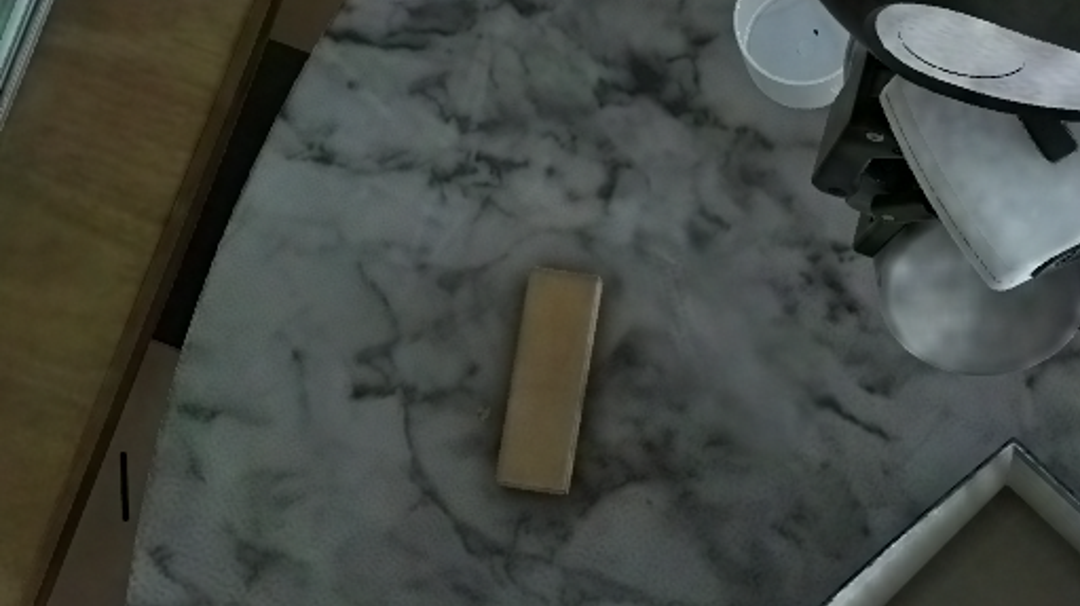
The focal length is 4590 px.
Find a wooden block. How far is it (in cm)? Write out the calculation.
Position in the image: (552, 309)
Endpoints: (531, 489), (566, 272)
Size in the image = sqrt((566 - 531)**2 + (489 - 272)**2) = 220 px
True size ~ 7.6 cm
Distance = focal length * true size / size in the image = 4590 * 7.6 / 220 = 158.6 cm
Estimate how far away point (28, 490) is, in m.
1.631
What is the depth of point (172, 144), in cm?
164.8
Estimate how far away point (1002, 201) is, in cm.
120.0
